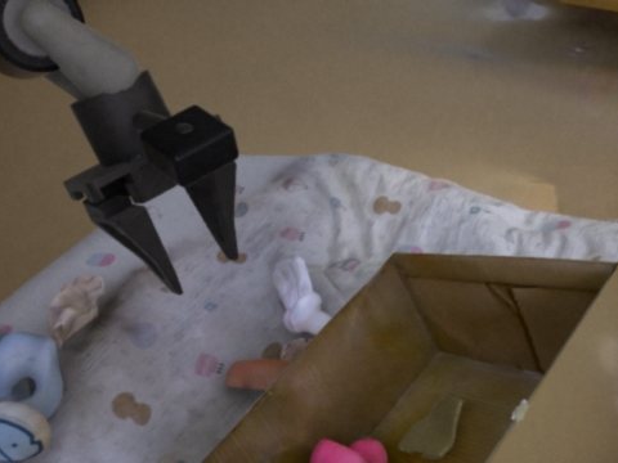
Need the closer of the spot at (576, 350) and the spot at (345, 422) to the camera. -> The spot at (576, 350) is closer to the camera.
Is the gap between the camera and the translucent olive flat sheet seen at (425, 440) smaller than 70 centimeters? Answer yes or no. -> Yes.
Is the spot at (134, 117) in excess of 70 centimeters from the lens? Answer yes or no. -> No.
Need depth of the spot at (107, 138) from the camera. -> Close to 52.3 centimeters.
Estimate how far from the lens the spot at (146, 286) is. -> It's about 69.1 centimeters away.
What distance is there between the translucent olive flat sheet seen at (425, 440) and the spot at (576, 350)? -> Just about 15.7 centimeters.
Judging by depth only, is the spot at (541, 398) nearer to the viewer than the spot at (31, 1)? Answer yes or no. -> Yes.
